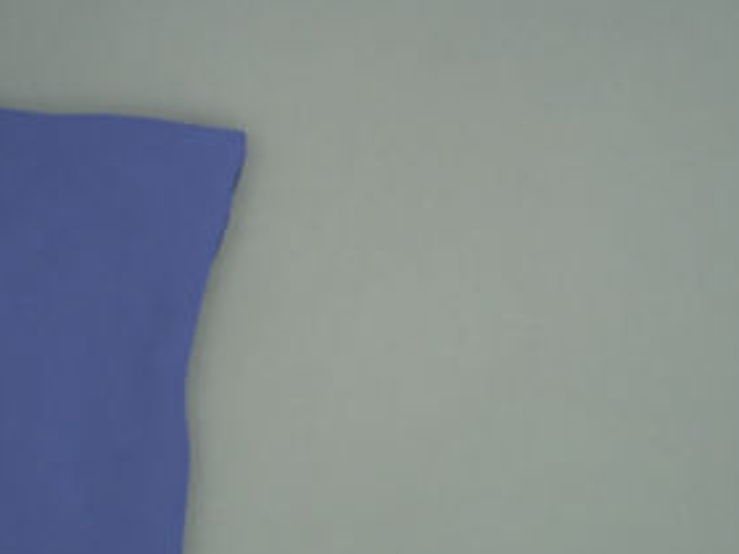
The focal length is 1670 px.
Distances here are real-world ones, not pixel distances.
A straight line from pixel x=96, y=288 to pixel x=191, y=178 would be 2.5 inches long.
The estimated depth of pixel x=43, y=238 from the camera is 27.9 inches.
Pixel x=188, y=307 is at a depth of 28.0 inches.
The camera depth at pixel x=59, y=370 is 27.6 inches.
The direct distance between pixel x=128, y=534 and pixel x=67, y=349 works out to 3.2 inches.
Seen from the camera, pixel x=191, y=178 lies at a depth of 28.4 inches.
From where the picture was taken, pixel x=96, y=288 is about 28.0 inches away.
